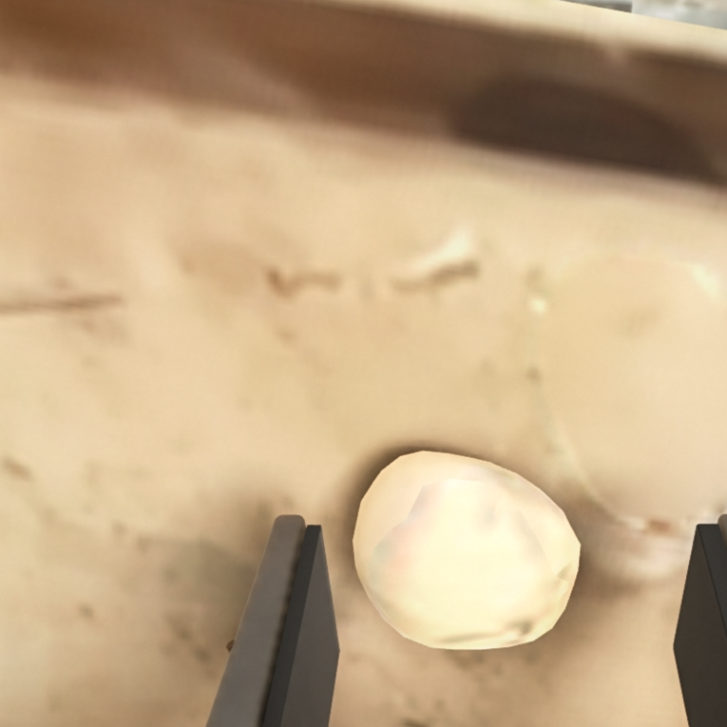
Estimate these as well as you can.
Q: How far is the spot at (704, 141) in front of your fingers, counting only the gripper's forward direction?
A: 0.048 metres
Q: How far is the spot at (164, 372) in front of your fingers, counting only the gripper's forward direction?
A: 0.034 metres
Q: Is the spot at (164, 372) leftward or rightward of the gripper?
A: left
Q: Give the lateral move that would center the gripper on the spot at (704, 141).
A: right: 0.031 metres
